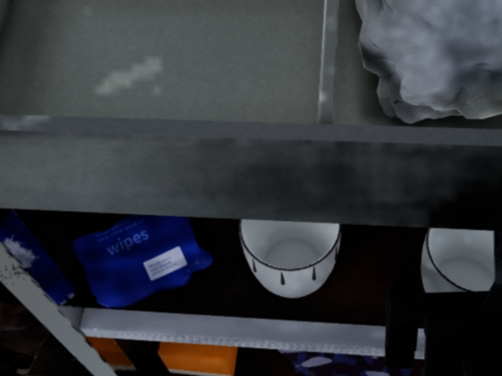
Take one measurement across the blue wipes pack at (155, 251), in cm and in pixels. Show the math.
Real size ≈ 9.8 cm
Opposite edges: (88, 280), (194, 235)
Apparent size = √((194 - 88)² + (280 - 235)²) = 115 px
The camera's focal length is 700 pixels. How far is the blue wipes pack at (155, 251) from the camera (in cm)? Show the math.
Depth = focal length · real size / apparent size = 700 · 9.8 / 115 = 59.7 cm
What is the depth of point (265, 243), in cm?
60.9
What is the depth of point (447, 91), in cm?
37.6
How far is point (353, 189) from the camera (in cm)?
34.9
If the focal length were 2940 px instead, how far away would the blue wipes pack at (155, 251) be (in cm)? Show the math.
Depth = focal length · real size / apparent size = 2940 · 9.8 / 115 = 250.5 cm
